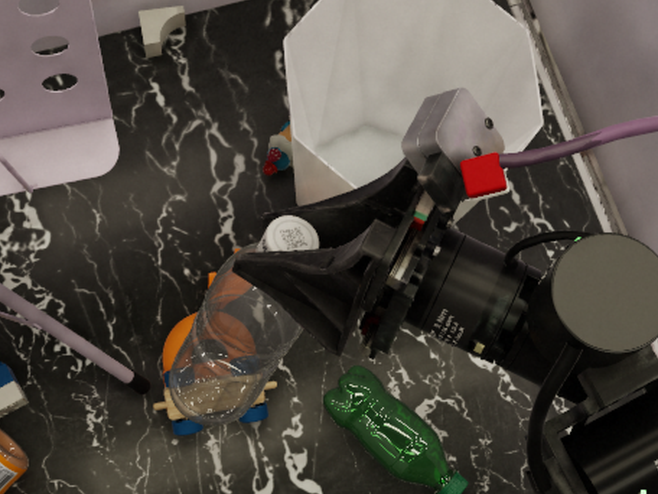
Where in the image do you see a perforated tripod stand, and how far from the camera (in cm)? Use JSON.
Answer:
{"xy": [28, 126], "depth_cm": 71.6}

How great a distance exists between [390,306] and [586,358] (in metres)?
0.107

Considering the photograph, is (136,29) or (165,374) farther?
(136,29)

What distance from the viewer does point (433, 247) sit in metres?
0.553

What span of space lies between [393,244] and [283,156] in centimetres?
63.0

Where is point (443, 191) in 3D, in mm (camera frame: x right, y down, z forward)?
(53, -25, 504)

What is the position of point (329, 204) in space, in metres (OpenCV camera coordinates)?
(0.000, -0.024, 0.617)

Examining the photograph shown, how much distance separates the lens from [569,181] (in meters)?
1.211

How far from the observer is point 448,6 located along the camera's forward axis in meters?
0.983

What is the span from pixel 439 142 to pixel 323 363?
649 mm

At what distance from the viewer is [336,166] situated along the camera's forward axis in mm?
1191

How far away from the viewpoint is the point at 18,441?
1.086 m

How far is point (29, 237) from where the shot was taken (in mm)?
1145

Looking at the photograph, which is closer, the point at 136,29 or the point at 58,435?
the point at 58,435

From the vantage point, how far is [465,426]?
1125 mm

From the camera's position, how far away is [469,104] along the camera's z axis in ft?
1.735

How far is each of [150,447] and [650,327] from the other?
69.9 cm

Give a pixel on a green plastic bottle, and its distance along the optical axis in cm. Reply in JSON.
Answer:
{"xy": [409, 447], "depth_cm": 105.3}
